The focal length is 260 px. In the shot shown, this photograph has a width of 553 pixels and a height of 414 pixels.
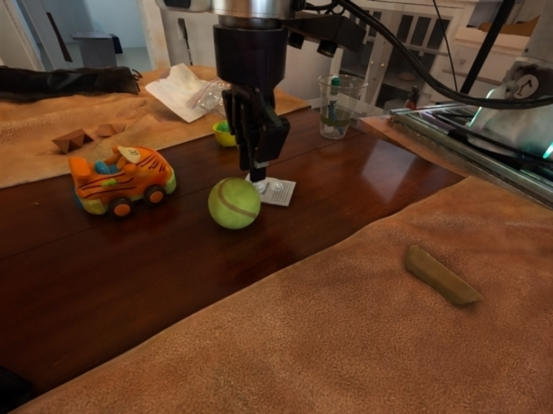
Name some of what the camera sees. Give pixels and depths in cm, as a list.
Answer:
- dark wooden block [72, 139]: 43.9 cm
- clear cup [339, 105]: 49.0 cm
- black fabric bag [31, 84]: 58.6 cm
- orange toy car [117, 179]: 32.4 cm
- light wooden block [113, 129]: 47.8 cm
- olive-green block [440, 278]: 26.2 cm

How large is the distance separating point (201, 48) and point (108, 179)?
1983 mm

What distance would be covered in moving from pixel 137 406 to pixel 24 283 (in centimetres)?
18.4

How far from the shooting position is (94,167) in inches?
12.75

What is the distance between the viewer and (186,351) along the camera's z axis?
21.0 centimetres

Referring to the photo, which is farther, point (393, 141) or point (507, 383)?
point (393, 141)

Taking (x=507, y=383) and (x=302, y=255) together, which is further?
(x=302, y=255)

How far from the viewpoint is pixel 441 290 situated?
258mm

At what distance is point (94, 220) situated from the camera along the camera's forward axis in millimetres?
329

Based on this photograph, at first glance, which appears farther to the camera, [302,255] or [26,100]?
[26,100]

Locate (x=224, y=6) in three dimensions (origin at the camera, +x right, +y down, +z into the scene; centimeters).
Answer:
(-4.4, -16.9, 21.6)

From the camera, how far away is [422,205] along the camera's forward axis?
0.378m

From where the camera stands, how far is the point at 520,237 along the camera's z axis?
33.1 cm

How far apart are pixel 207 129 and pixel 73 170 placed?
283 millimetres

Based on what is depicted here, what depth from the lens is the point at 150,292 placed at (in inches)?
10.03

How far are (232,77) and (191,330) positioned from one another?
241 mm

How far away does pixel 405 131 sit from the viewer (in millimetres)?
653

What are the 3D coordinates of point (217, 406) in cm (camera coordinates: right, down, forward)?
(-4.2, 14.3, 18.3)
